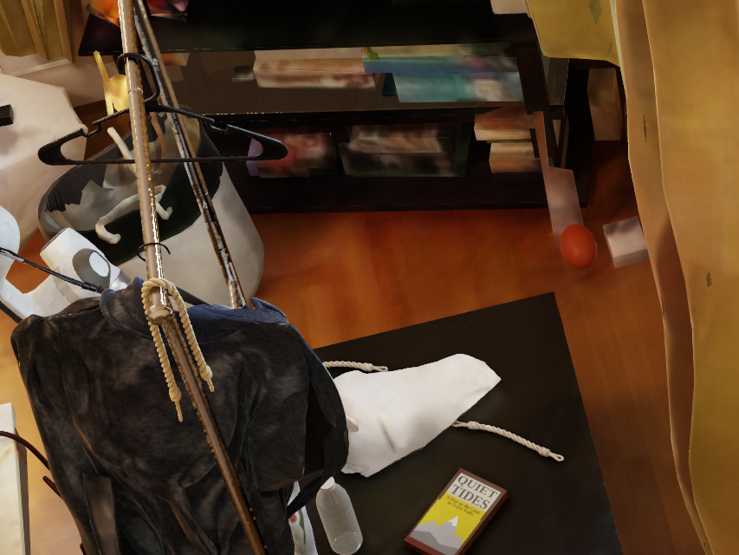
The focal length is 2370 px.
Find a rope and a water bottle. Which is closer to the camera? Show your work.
Rope: at (188, 330), depth ≈ 326.8 cm
Water bottle: at (346, 544), depth ≈ 429.4 cm
Depths: 326.8 < 429.4
Closer: rope
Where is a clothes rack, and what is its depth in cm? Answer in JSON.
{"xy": [162, 313], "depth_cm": 317.6}
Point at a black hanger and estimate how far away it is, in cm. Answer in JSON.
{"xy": [279, 147], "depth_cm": 364.6}
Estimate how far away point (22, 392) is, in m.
5.309
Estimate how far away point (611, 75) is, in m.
5.405
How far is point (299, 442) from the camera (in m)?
3.495
